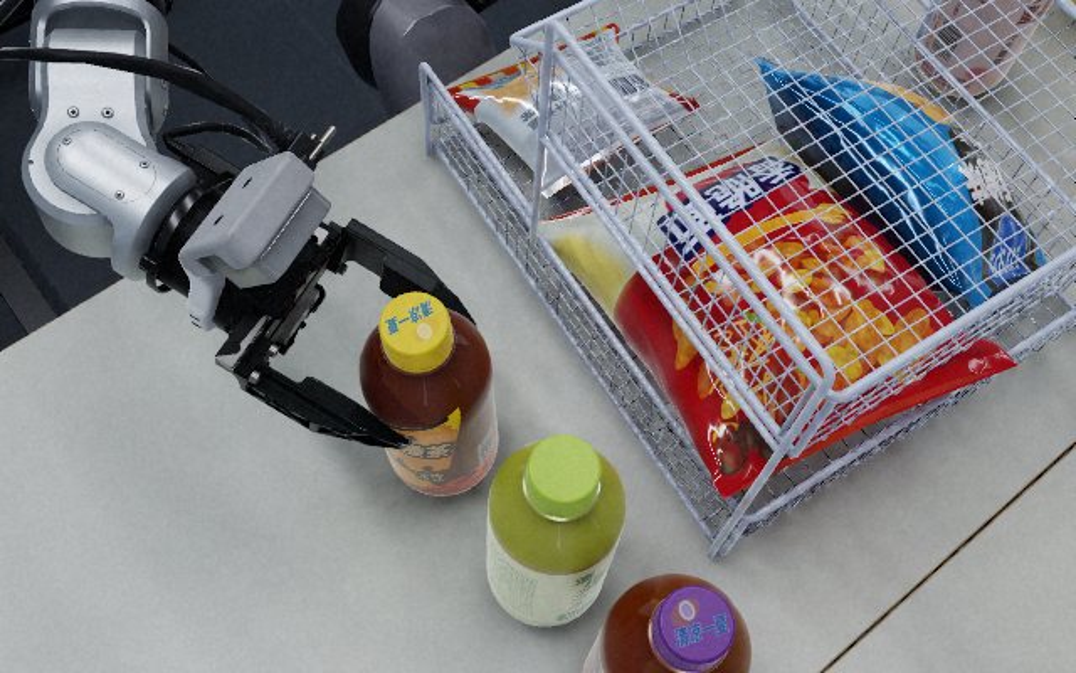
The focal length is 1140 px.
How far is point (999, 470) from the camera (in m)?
0.625
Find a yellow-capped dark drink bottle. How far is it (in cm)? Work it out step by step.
Location: (451, 434)
Endpoints: (380, 418), (494, 390)
Size in the image = sqrt((494 - 380)^2 + (418 - 390)^2) = 117 px
Physical size ≈ 5.2 cm
Depth = focal length * physical size / size in the image = 1140 * 5.2 / 117 = 50.7 cm
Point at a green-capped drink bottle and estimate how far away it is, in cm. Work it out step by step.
Location: (528, 559)
Endpoints: (487, 523), (616, 547)
Size in the image = sqrt((616 - 487)^2 + (547 - 523)^2) = 131 px
Physical size ≈ 5.5 cm
Depth = focal length * physical size / size in the image = 1140 * 5.5 / 131 = 47.9 cm
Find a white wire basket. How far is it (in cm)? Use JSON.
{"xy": [685, 214], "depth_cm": 43.4}
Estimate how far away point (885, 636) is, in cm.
58.3
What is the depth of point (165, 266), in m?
0.499
